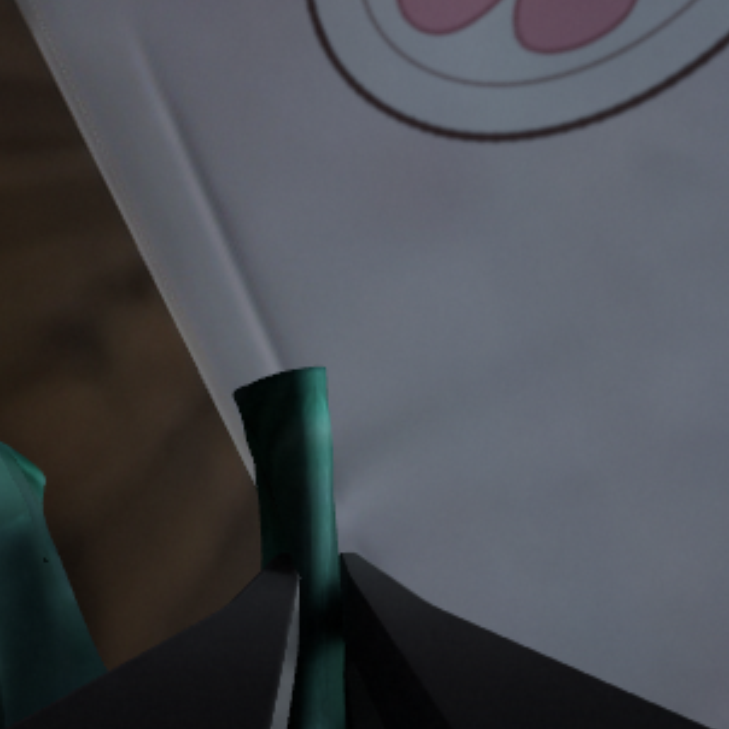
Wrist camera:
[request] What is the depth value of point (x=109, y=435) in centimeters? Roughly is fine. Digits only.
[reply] 24
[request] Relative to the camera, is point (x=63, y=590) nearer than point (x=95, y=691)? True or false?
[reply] False
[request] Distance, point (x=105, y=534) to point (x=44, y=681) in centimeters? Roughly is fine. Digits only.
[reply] 7
